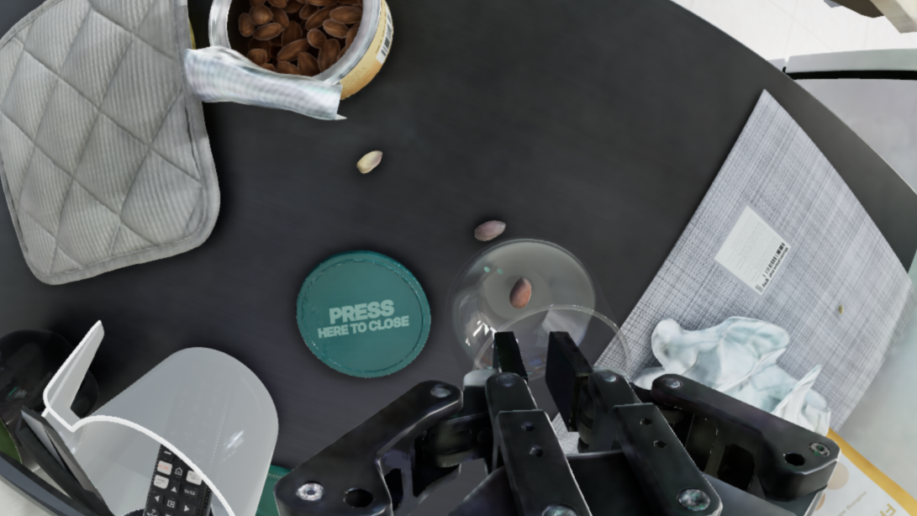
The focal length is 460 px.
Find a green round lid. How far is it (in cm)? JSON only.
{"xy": [358, 295], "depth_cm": 28.0}
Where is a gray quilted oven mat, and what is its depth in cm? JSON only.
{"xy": [91, 170], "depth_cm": 22.7}
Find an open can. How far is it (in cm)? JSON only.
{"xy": [321, 98], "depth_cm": 18.0}
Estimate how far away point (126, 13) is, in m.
0.196
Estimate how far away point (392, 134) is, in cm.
25.5
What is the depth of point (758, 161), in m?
0.265
